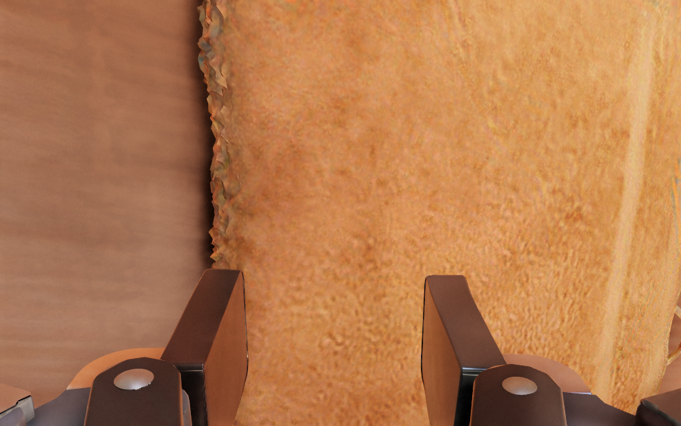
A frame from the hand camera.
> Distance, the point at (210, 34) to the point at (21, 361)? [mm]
81
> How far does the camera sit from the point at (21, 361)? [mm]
157
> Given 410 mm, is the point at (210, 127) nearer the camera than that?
Yes
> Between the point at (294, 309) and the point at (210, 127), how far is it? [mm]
49
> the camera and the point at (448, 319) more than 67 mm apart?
Yes
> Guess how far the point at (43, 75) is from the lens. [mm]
143
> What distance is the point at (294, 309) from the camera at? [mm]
179
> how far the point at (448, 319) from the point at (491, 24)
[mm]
99
